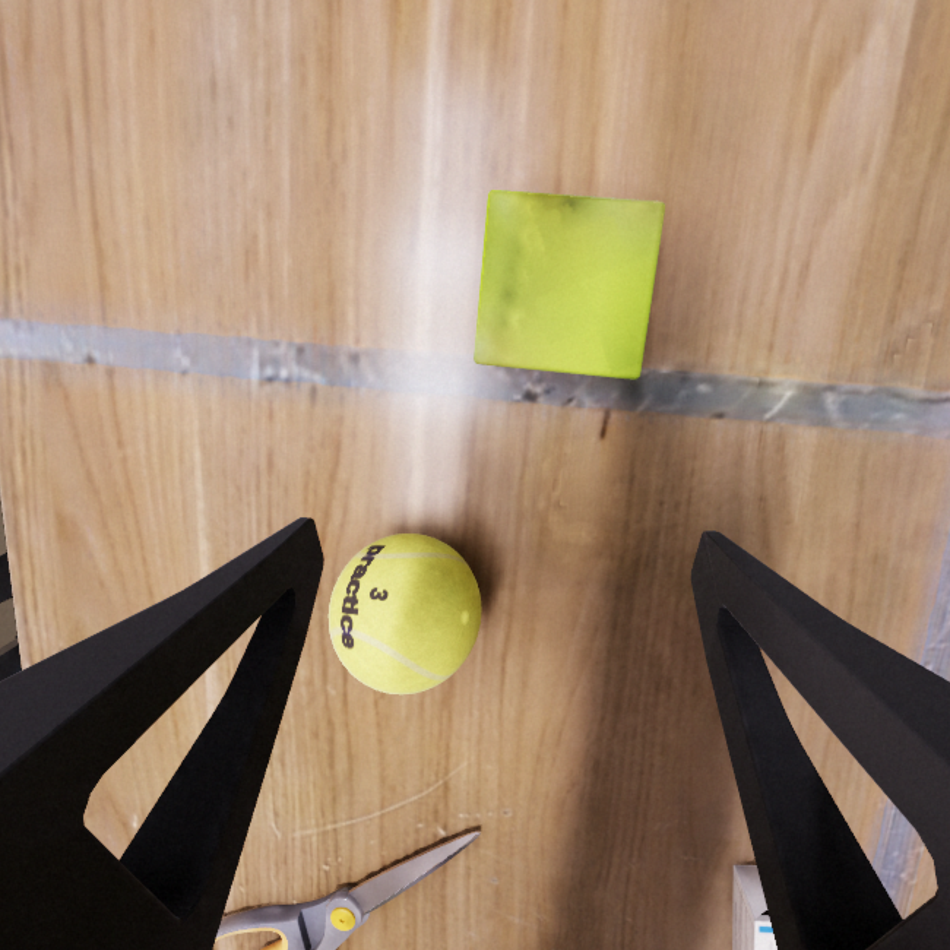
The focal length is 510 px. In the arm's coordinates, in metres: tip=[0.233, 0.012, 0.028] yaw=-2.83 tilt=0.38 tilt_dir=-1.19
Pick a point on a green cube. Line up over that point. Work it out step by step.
Green cube: at (559, 274)
Spot straight below the gripper: (517, 432)
Gap right in the image ≈ 0.013 m
Gap up in the image ≈ 0.064 m
Image right, in the arm's axes = (cos(yaw), sin(yaw)) = (cos(-2.83), sin(-2.83)) = (-0.952, -0.307)
Image up, in the arm's axes = (-sin(yaw), cos(yaw)) = (0.307, -0.952)
Move = gap right * image right + gap up * image up = 0.013 * (-0.952, -0.307) + 0.064 * (0.307, -0.952) = (0.007, -0.065) m
Goal = tip + move = (0.233, 0.012) + (0.007, -0.065) = (0.240, -0.053) m
Length of the move = sqrt(0.007^2 + (-0.065)^2) = 0.065 m
Lined up before moving (within 0.02 m)? 0.065 >= 0.02, so no
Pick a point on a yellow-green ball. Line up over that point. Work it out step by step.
Yellow-green ball: at (424, 589)
Spot straight below the gripper: (517, 432)
Gap right in the image ≈ -0.032 m
Gap up in the image ≈ -0.052 m
Image right, in the arm's axes = (cos(yaw), sin(yaw)) = (cos(-2.83), sin(-2.83)) = (-0.952, -0.307)
Image up, in the arm's axes = (-sin(yaw), cos(yaw)) = (0.307, -0.952)
Move = gap right * image right + gap up * image up = -0.032 * (-0.952, -0.307) + (-0.052) * (0.307, -0.952) = (0.014, 0.059) m
Goal = tip + move = (0.233, 0.012) + (0.014, 0.059) = (0.247, 0.071) m
Length of the move = sqrt(0.014^2 + 0.059^2) = 0.061 m
Lined up before moving (within 0.02 m)? 0.061 >= 0.02, so no
